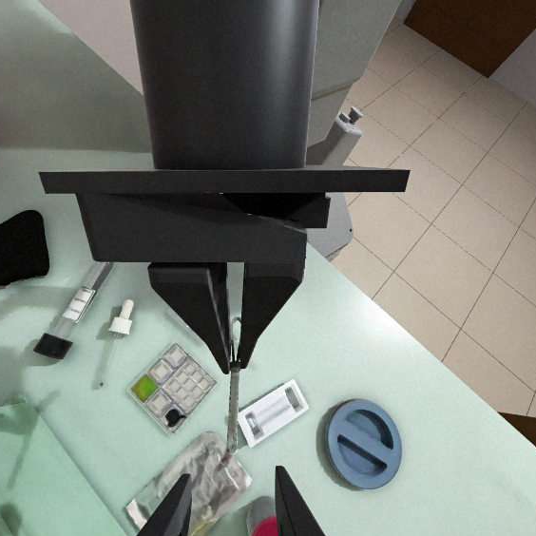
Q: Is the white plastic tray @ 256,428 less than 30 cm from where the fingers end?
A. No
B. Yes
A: B
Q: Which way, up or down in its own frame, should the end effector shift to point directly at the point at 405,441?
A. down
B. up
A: A
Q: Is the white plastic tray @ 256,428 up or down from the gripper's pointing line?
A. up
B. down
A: B
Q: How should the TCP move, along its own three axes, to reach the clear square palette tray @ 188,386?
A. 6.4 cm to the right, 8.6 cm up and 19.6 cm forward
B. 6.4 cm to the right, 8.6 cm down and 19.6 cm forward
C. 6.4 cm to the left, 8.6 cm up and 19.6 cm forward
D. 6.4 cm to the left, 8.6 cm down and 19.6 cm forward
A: D
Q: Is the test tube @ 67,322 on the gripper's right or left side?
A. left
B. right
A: A
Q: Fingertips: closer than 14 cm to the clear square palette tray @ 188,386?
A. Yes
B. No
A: B
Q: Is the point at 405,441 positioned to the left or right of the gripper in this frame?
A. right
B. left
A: A
